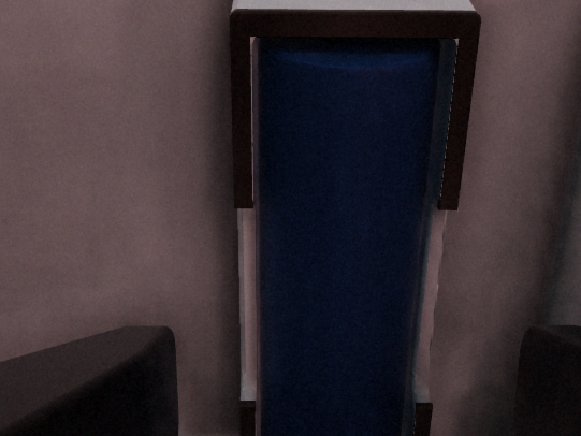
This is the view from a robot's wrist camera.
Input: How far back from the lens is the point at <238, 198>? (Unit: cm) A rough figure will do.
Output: 7 cm.
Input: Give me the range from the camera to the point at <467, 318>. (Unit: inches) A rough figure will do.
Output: Estimated at 4 in.
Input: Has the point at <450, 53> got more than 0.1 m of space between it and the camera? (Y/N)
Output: N
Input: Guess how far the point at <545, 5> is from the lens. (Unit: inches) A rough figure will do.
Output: It's roughly 3 in from the lens.
